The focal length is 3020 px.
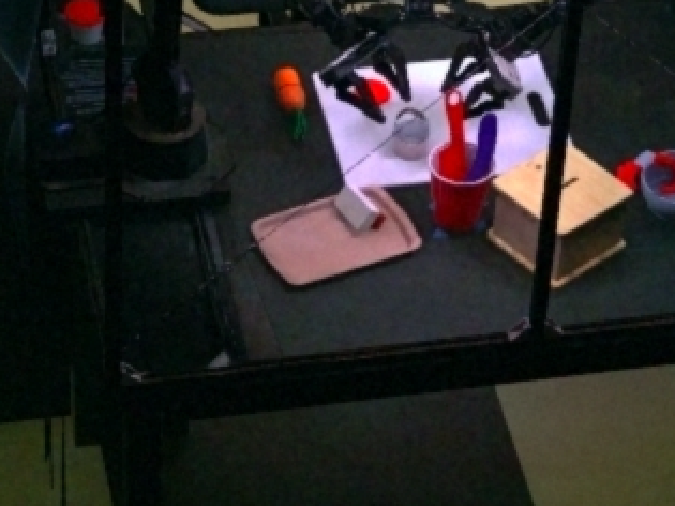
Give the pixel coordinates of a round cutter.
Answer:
(410, 131)

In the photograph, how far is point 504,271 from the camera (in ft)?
14.46

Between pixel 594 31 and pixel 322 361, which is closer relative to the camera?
pixel 322 361

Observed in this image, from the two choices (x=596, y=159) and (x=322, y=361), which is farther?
(x=596, y=159)

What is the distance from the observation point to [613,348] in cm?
431.9

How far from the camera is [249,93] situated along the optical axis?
467.6cm

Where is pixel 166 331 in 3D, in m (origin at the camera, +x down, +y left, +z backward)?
(0.111, 0.243, -4.289)

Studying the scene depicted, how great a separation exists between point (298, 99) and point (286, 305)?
418 mm

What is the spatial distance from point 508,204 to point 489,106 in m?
0.17

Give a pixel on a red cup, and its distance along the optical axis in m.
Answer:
(463,198), 4.404 m

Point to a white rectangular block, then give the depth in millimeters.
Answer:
[361, 209], 4439 millimeters

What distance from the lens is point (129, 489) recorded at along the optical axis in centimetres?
433.9

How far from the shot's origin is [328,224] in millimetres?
4461

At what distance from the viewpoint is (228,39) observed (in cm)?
476.9

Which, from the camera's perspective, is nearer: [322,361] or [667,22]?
[322,361]

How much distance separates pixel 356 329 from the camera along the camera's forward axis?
169.57 inches

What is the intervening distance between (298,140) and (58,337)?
2.278ft

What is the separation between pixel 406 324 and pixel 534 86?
0.57 meters

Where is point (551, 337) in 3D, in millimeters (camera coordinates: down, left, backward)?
(120, -304, -4282)

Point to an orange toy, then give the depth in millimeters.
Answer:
(292,99), 4613 millimeters

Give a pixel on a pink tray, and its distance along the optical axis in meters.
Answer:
[335, 249], 4.421 meters

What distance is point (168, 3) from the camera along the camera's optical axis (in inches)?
169.11
